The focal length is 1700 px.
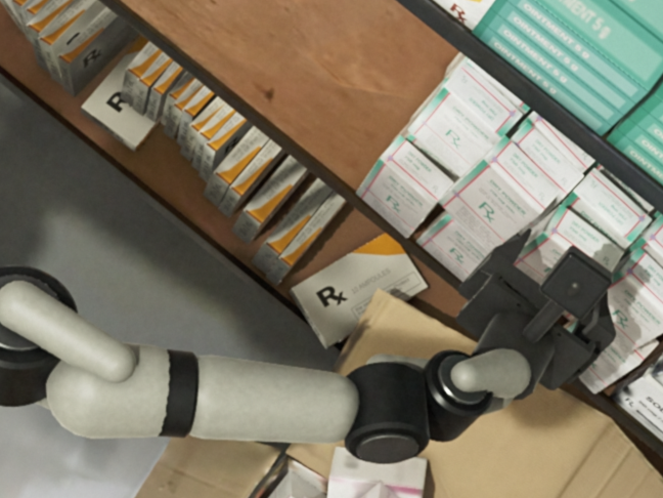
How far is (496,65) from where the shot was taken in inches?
50.93

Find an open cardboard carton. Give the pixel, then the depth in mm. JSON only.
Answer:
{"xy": [211, 497], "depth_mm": 1970}

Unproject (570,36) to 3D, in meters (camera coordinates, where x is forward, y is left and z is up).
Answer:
(1.217, -0.171, 0.152)

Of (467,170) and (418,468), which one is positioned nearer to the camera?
(467,170)

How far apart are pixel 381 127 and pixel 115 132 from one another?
0.43m

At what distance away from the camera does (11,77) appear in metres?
1.98

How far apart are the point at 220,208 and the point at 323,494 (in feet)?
1.19

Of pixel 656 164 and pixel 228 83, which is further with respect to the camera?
pixel 228 83

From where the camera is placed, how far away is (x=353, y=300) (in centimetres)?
198.2

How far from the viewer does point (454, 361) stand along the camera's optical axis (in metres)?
1.30

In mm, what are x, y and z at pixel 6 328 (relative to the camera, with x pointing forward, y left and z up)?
(1203, 231, -56)

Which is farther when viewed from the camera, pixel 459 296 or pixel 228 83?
pixel 459 296

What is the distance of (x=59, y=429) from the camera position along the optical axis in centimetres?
223.6

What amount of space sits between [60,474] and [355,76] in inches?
31.74

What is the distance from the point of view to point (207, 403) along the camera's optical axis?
122.5 centimetres

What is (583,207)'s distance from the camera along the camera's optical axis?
1.46 meters

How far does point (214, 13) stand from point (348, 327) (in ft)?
1.52

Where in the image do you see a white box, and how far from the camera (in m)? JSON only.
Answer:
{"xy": [460, 139], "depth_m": 1.500}

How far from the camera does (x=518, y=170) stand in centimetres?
144.0
